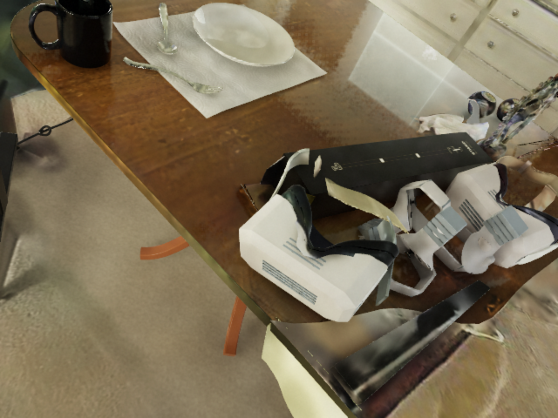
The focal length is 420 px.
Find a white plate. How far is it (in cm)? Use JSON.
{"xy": [252, 44], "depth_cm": 90.5}
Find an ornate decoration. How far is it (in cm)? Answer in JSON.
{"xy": [493, 151], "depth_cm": 92.3}
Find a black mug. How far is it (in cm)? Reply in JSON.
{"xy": [79, 35], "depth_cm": 65.4}
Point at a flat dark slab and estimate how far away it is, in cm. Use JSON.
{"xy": [385, 360], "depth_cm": 53.3}
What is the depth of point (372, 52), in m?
1.089
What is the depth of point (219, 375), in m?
1.247
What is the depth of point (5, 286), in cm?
120.5
